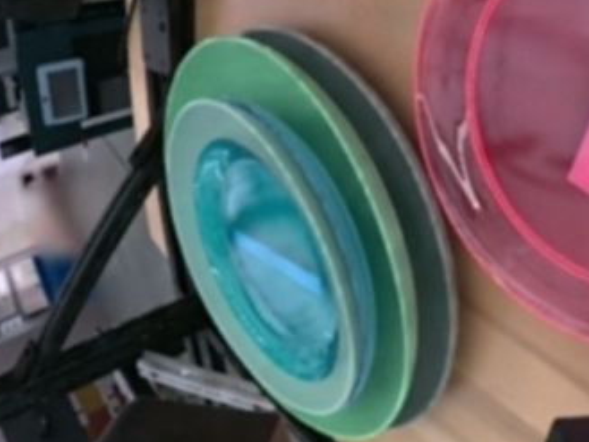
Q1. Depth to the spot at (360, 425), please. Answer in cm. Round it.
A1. 28 centimeters.

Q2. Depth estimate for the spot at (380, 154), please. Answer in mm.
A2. 231 millimeters.

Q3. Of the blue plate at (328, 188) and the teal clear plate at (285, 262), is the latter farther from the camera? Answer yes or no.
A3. Yes.

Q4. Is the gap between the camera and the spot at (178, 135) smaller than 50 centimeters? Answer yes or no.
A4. Yes.

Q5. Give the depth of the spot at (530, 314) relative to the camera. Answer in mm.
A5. 190 millimeters.

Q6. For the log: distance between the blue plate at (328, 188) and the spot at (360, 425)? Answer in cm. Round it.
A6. 15 centimeters.

